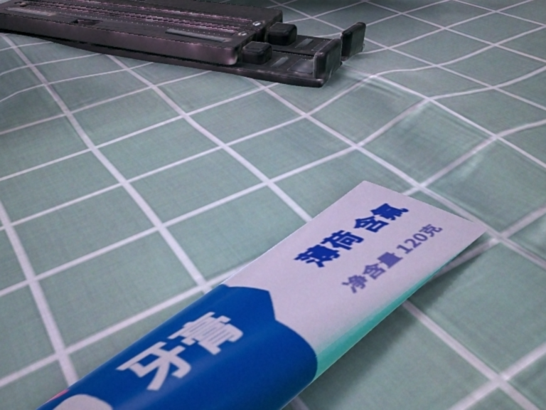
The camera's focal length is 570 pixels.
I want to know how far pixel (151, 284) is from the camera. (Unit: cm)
18.9 centimetres.
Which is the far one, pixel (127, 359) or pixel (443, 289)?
Pixel (443, 289).
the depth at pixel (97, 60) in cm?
35.4 centimetres.
